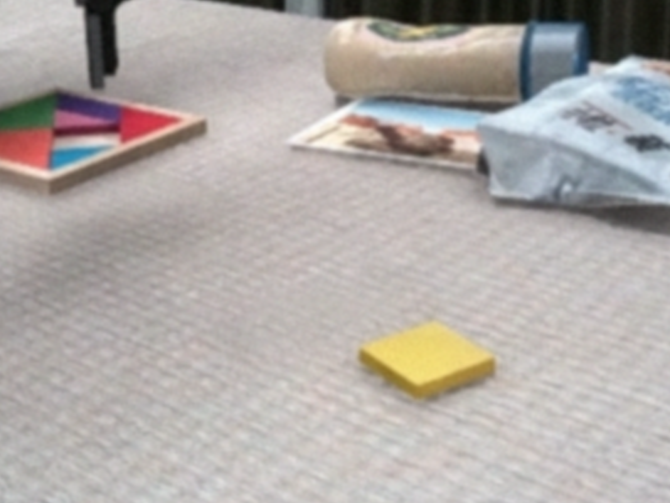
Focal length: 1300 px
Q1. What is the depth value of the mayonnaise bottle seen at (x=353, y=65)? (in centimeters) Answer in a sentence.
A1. The range from the camera to the mayonnaise bottle seen at (x=353, y=65) is 76.5 centimetres.

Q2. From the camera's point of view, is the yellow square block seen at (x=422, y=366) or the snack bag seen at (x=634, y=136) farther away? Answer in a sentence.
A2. From the camera's viewpoint, the farther of the snack bag seen at (x=634, y=136) and the yellow square block seen at (x=422, y=366) is the snack bag.

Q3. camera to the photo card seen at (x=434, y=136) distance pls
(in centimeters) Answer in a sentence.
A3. From the viewpoint of this photo, the photo card seen at (x=434, y=136) is 71.3 centimetres away.

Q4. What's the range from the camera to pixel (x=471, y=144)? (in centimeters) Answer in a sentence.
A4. Along the camera's viewing axis, pixel (x=471, y=144) is 70.0 centimetres out.

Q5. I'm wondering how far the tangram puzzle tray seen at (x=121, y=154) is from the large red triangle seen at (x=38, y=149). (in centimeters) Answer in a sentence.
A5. The distance separating the large red triangle seen at (x=38, y=149) and the tangram puzzle tray seen at (x=121, y=154) is roughly 4.5 centimetres.

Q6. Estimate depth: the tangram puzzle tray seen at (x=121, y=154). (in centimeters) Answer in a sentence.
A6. The depth of the tangram puzzle tray seen at (x=121, y=154) is 68.2 centimetres.

